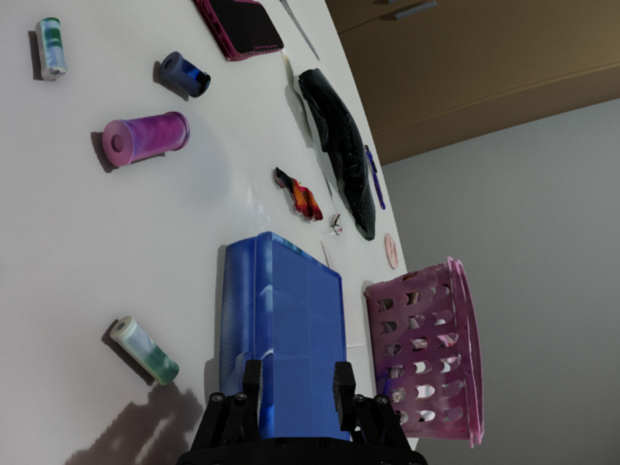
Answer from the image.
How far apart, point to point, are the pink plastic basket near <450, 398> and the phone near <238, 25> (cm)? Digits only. 49.0
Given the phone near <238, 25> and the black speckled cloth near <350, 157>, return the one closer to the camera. phone
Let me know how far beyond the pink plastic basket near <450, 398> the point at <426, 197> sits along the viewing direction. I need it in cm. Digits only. 123.4
